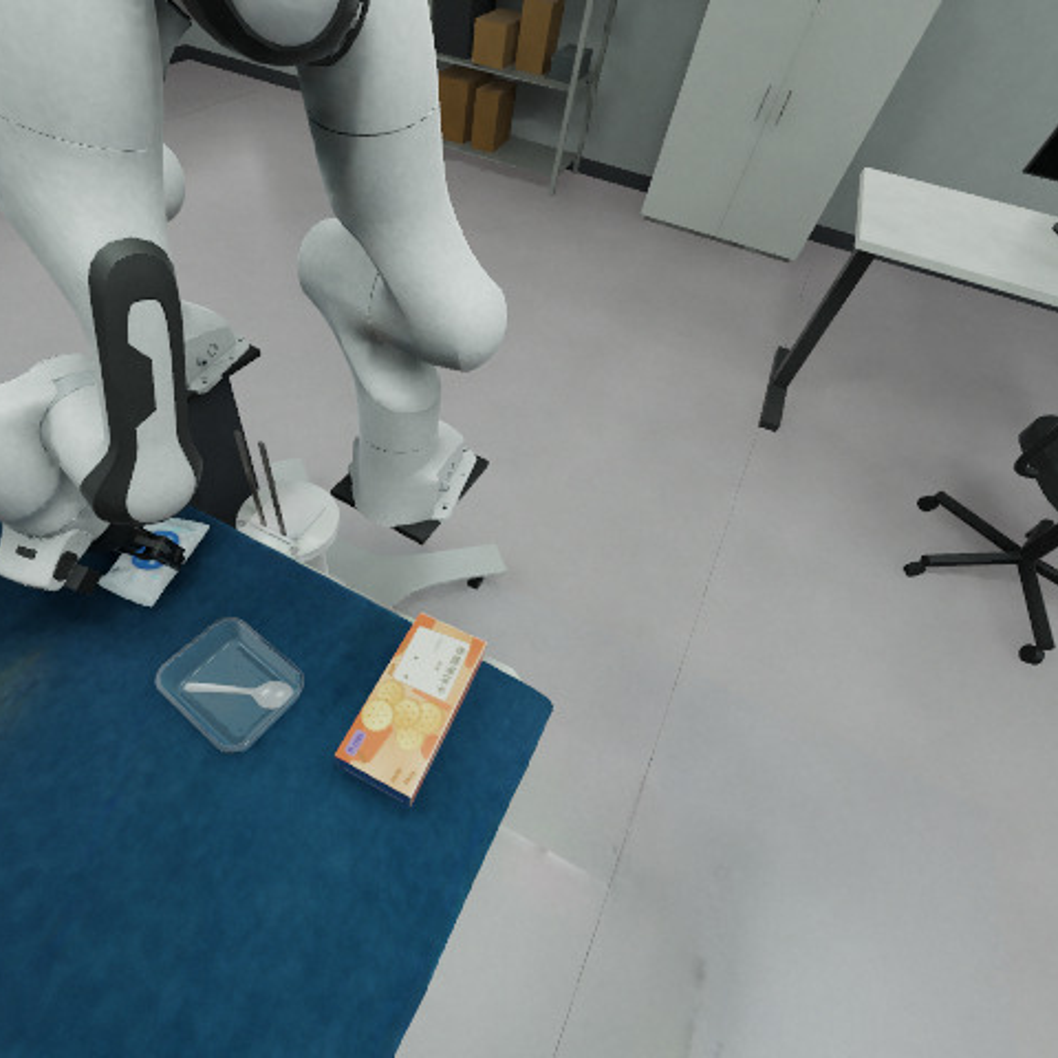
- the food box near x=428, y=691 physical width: 9.5 cm
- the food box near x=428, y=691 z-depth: 65.8 cm
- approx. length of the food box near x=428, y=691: 20.3 cm
